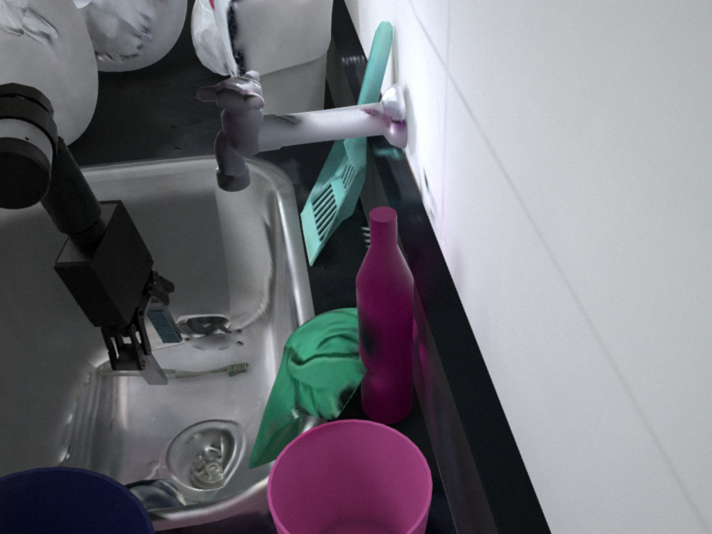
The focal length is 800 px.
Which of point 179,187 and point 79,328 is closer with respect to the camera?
point 179,187

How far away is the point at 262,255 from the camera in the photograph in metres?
0.989

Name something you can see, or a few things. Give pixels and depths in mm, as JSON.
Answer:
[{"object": "green cloth", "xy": [323, 344], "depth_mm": 626}, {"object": "teal litter scoop", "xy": [338, 161], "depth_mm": 809}]

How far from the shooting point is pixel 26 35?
34.27 inches

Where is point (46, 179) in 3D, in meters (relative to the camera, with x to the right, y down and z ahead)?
(-0.245, -0.070, 0.633)

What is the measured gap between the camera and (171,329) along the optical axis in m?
0.941

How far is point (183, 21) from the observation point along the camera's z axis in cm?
114.5

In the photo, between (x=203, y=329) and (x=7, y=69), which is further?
(x=203, y=329)

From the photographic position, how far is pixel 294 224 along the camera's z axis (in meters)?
0.831

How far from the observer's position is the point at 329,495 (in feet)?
1.735

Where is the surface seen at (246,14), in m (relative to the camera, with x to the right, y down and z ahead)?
(-0.119, -0.274, 0.865)

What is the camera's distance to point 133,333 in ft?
2.752

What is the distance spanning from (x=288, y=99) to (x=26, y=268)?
1.245 ft

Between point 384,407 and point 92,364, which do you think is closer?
point 384,407

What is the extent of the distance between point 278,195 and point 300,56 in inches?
6.45

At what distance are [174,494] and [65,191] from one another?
1.031ft

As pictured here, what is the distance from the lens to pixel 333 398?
583 mm

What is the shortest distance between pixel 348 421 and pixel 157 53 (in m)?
0.787
